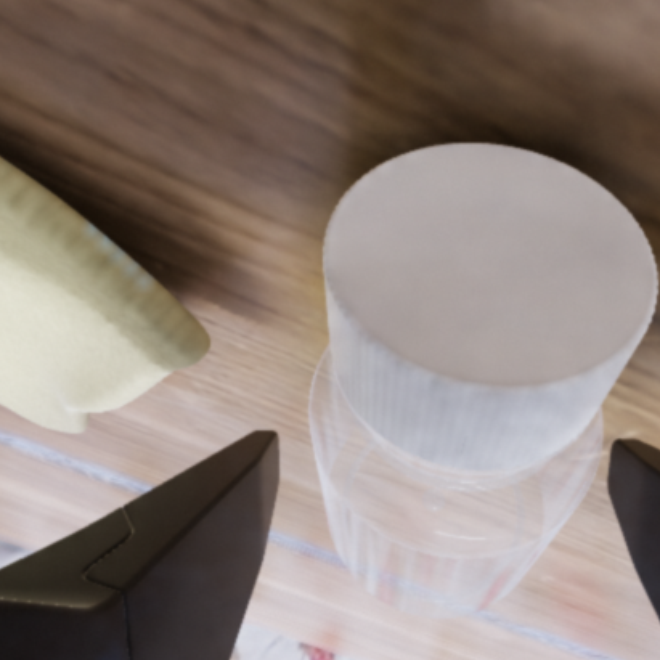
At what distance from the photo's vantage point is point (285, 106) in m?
0.086

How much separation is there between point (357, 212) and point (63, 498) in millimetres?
306

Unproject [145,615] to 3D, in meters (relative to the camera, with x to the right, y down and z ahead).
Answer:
(-0.018, 0.028, 0.064)

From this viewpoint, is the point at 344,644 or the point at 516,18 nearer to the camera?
the point at 516,18

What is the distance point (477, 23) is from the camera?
0.221ft

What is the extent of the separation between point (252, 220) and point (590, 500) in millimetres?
121

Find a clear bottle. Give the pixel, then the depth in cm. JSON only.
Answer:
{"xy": [508, 517], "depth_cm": 7.9}

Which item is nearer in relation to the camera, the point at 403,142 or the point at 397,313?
the point at 397,313

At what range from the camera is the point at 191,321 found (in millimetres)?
116

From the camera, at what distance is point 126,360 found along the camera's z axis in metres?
0.127

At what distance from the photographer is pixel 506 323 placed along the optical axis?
0.193 feet

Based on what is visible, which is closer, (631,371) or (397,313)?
(397,313)

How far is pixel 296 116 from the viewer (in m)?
0.087

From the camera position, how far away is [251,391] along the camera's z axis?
166mm

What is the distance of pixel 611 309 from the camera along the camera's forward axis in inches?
2.32

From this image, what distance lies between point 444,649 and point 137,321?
1.176 feet

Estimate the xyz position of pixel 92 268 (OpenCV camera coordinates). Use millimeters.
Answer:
(-41, -11, 110)

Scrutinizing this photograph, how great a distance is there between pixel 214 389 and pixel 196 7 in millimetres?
112

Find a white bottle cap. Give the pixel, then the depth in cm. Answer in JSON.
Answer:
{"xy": [540, 296], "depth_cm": 6.0}

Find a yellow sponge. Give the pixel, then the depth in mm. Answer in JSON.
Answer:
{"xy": [36, 293], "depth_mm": 133}
